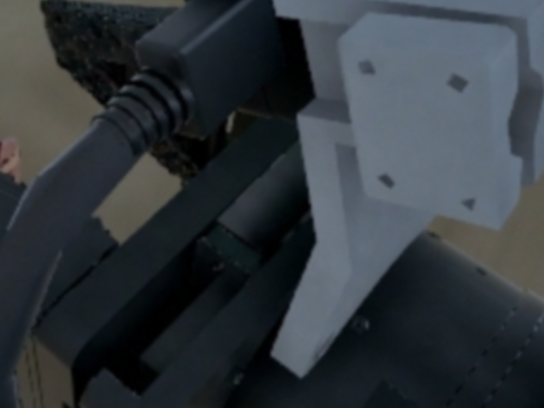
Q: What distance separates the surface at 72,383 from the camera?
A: about 13.0 cm
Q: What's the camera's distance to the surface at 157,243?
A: about 13.7 cm
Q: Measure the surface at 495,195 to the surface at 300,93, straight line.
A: about 4.1 cm
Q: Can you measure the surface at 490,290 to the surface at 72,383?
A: about 7.3 cm
